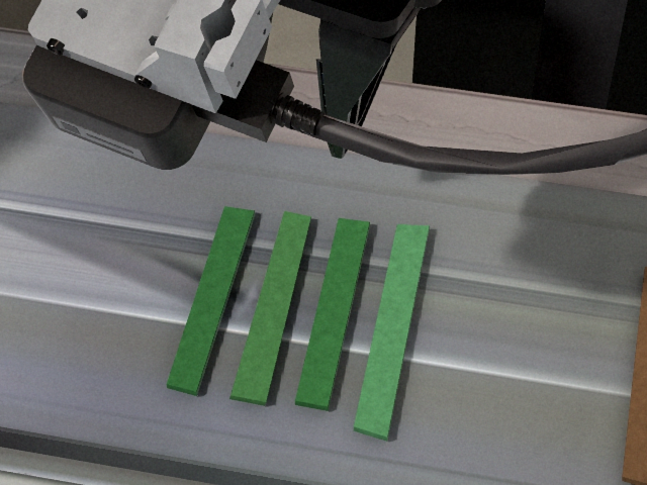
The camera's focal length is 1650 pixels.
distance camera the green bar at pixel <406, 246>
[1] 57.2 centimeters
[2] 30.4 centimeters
1
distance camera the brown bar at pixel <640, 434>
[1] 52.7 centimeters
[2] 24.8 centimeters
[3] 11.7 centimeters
1
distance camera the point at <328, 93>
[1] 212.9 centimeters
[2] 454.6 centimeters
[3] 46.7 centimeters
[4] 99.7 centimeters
3
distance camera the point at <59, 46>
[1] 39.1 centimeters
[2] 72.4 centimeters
1
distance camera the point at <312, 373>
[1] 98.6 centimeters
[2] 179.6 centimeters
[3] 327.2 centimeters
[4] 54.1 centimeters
4
